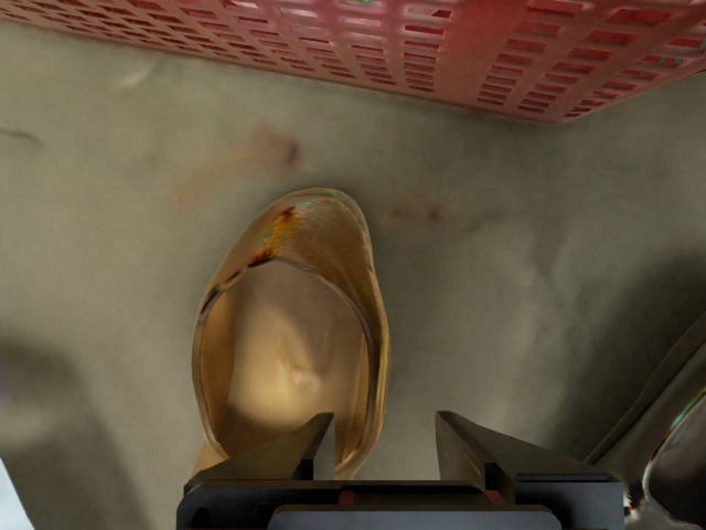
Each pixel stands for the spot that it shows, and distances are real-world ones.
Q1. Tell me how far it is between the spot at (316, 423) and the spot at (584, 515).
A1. 3.2 inches

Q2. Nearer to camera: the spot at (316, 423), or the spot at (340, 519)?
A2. the spot at (340, 519)

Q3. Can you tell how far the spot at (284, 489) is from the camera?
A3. 3.9 inches

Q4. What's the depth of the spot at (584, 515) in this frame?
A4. 4.1 inches

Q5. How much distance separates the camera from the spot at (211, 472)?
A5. 4.5 inches

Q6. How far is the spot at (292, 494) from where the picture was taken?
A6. 3.9 inches

